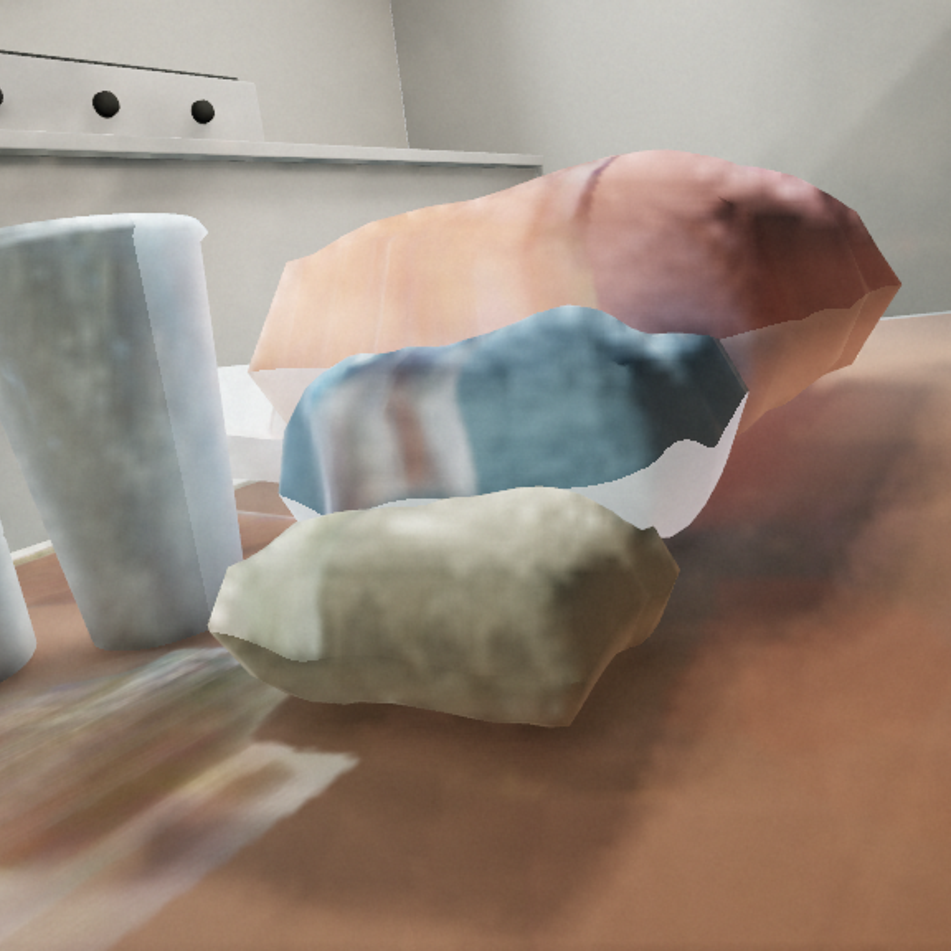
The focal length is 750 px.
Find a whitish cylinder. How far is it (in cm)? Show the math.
Pixel: (119, 406)
Endpoints: (63, 218), (110, 650)
Apparent size = √((110 − 63)² + (650 − 218)²) = 435 px
Actual size ≈ 11.8 cm
Distance from the camera = focal length × actual size ÷ apparent size = 750 × 11.8 ÷ 435 = 20.3 cm
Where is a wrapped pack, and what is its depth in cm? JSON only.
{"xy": [476, 593], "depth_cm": 13.2}
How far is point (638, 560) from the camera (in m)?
0.15
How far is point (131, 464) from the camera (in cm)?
20.0
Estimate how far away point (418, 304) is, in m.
0.26
